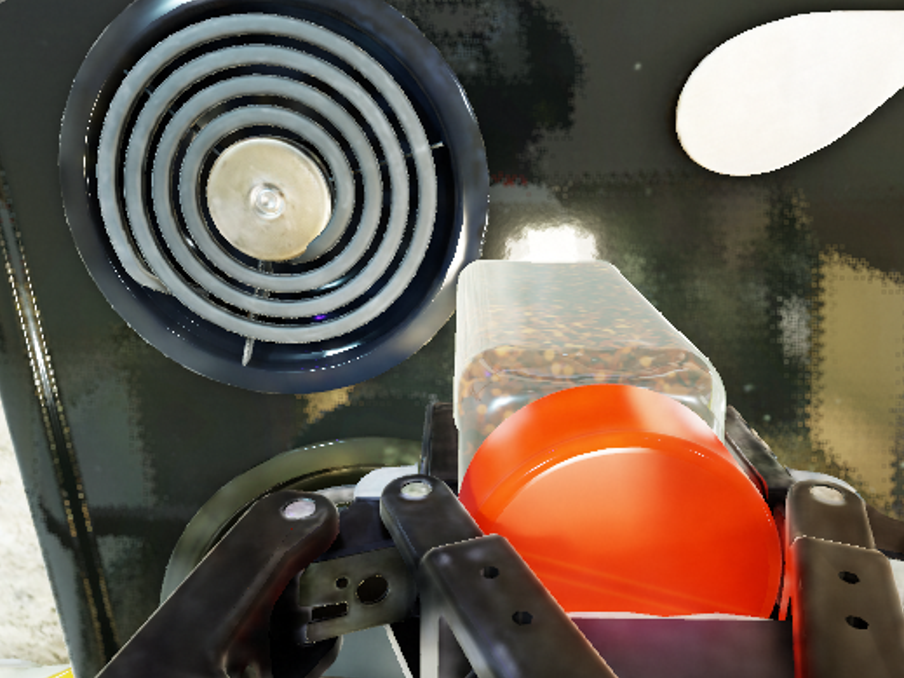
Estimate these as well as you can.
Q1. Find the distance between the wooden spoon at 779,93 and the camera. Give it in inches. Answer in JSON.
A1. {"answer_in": 11.6}

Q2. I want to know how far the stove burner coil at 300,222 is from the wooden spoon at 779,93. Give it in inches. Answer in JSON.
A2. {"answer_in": 8.3}

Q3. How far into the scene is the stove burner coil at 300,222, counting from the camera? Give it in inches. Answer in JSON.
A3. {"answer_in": 12.0}

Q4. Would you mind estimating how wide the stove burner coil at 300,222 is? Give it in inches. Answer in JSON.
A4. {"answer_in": 5.7}

